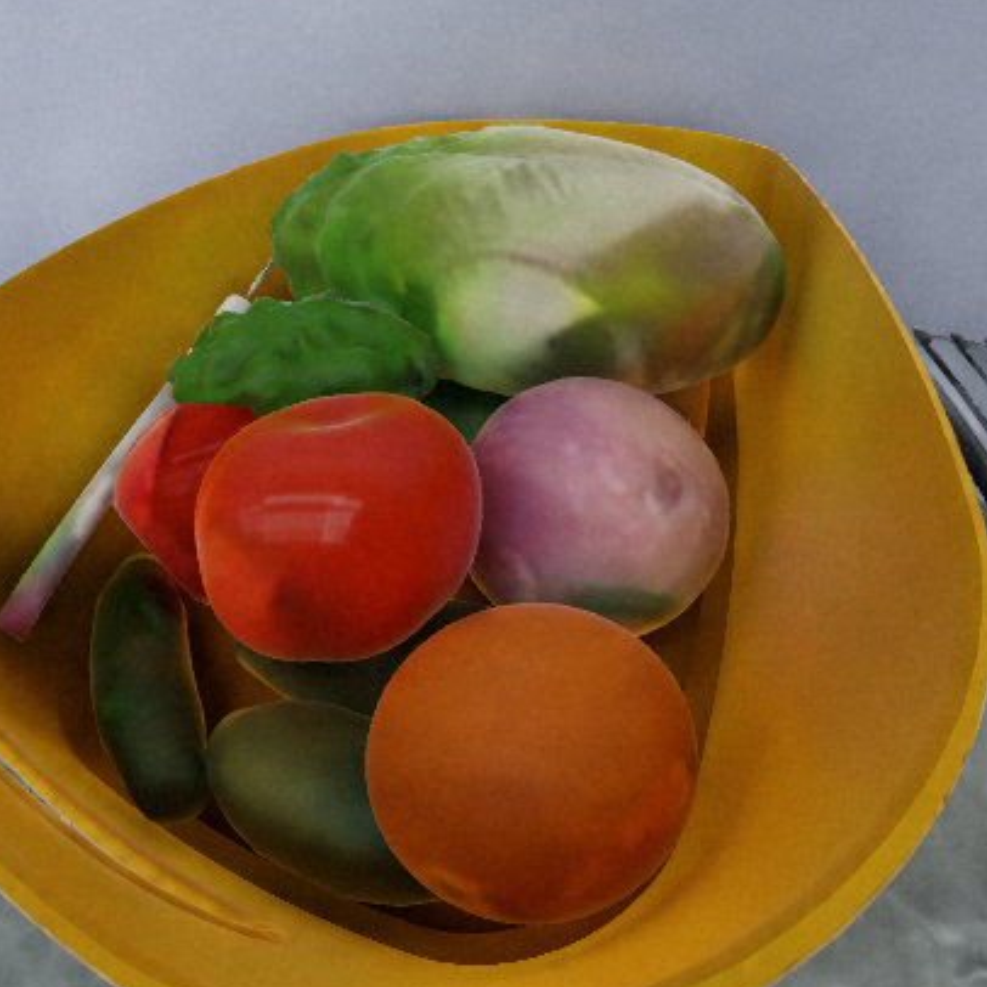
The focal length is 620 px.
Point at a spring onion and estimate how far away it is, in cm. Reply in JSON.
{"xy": [96, 492], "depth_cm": 15.9}
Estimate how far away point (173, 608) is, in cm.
16.8
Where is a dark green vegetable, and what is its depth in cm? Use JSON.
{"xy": [137, 618], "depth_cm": 15.1}
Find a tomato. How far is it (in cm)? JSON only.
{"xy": [368, 482], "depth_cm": 10.7}
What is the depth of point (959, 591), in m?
0.039
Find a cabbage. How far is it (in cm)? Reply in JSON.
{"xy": [628, 302], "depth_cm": 14.6}
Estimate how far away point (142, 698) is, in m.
0.124
